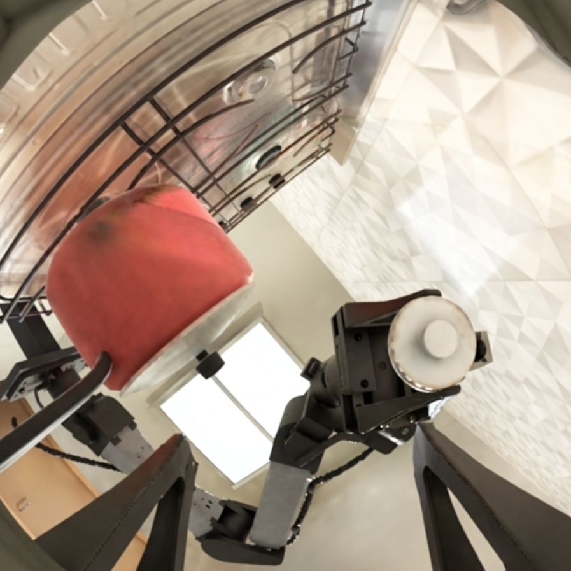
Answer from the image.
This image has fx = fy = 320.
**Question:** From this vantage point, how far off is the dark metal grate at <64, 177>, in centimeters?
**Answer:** Roughly 19.9 cm from the viewpoint.

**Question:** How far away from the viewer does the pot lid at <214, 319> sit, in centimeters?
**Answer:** Around 25.1 cm.

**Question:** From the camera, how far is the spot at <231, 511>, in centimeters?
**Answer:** About 40.4 cm from the camera.

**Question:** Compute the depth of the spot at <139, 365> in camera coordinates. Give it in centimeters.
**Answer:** The depth is 22.3 cm.

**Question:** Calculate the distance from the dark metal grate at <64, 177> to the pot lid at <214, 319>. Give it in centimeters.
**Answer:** Estimated: 17.1 cm.

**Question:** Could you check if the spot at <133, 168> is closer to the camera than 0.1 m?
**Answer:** No.

